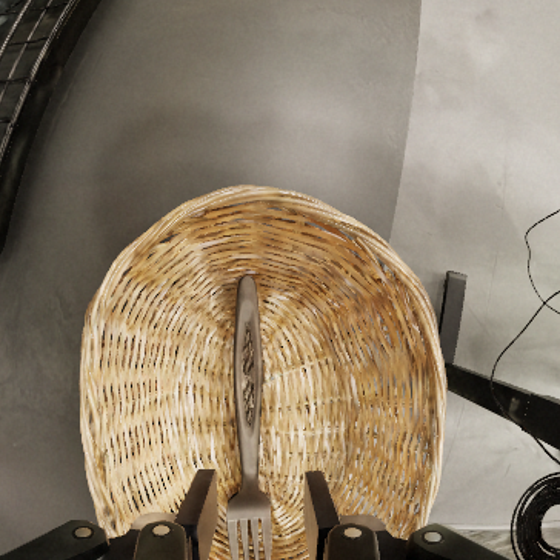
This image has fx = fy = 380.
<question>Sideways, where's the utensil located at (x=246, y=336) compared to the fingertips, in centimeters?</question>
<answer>left 0.7</answer>
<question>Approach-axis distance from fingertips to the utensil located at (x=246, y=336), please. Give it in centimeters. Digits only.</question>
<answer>6.1</answer>
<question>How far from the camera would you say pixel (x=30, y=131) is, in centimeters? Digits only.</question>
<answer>17.7</answer>
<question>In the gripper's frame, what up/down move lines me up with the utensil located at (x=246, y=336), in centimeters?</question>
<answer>up 5.2</answer>
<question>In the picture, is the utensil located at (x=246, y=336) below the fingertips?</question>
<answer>no</answer>
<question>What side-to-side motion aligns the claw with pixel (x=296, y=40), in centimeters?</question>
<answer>right 2.1</answer>
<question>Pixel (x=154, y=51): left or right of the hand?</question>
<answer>left</answer>
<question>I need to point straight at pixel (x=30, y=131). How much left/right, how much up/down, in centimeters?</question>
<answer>left 13.7, then up 17.1</answer>
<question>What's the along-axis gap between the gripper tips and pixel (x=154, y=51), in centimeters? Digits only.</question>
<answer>7.9</answer>
